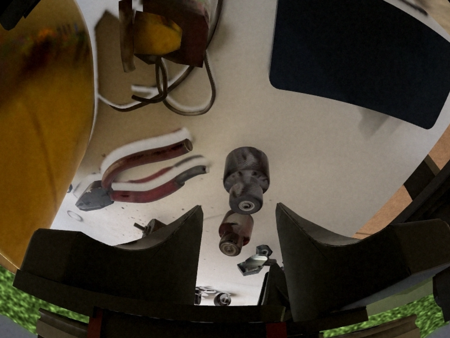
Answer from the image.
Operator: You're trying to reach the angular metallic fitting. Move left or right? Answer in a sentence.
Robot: It's right for the angular metallic fitting.
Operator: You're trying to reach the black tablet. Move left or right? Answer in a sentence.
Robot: It's right for the black tablet.
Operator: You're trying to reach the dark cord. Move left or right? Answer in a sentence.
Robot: It's left for the dark cord.
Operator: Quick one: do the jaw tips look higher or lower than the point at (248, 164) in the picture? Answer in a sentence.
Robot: In the picture, the jaw tips appear lower than the point at (248, 164).
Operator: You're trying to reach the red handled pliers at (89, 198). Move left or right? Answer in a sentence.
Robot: It's left for the red handled pliers.
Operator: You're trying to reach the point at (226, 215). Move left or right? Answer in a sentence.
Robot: It's left for the point at (226, 215).
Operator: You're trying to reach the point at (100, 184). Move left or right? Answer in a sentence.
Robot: It's left for the point at (100, 184).
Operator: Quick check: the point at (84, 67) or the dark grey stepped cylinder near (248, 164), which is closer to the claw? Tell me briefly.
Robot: the dark grey stepped cylinder near (248, 164)
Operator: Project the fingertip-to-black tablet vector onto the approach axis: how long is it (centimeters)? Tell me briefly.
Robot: Still 4.9cm.
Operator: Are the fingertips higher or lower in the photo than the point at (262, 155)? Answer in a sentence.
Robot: In the photo, the fingertips appear lower than the point at (262, 155).
